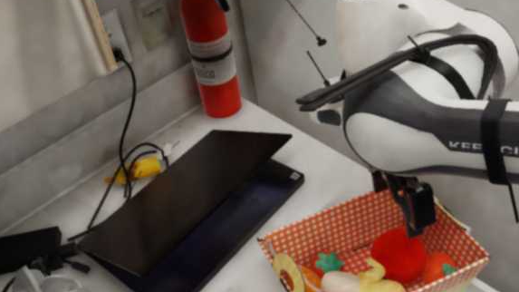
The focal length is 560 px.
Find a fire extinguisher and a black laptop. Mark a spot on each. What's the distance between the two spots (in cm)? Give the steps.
Fire extinguisher: at (211, 33), depth: about 105.7 cm
Black laptop: at (221, 174), depth: about 94.7 cm
Difference in the image plane: about 26.1 cm
Depth difference = 105.7 - 94.7 = 11.0 cm
Total distance = sqrt(difference in the image plane^2 + depth difference^2) = sqrt(26.1^2 + 11.0^2) = 28.3 cm
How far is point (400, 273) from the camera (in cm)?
78.1
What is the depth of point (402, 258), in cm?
77.6
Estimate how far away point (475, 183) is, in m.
0.943
